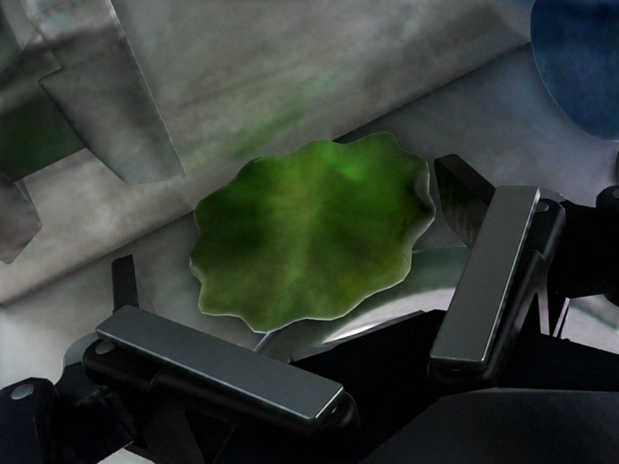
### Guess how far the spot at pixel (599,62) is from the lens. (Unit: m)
0.212 m

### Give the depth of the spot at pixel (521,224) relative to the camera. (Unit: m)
0.167 m

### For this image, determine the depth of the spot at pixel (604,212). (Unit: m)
0.177 m

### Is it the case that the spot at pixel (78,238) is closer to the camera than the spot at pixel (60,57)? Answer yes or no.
No

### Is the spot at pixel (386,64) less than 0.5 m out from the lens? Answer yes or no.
Yes

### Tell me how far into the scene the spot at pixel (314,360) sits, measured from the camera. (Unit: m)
0.161 m

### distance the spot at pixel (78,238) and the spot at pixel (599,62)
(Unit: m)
0.150 m

